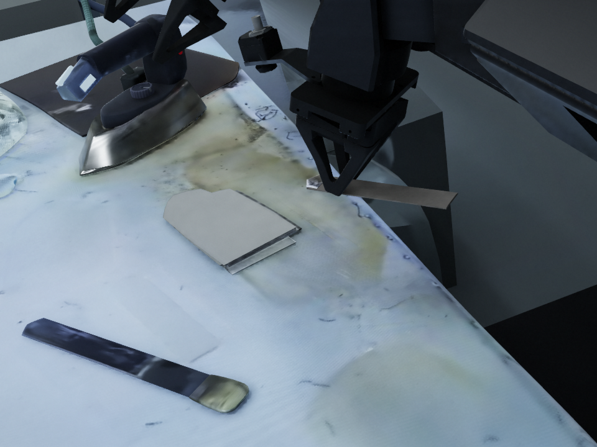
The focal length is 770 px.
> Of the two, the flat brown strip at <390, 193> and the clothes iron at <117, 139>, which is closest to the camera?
flat brown strip
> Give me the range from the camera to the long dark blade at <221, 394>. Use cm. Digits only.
52.3
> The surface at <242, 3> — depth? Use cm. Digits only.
246.8
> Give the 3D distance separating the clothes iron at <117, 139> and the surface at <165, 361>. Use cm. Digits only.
38.1
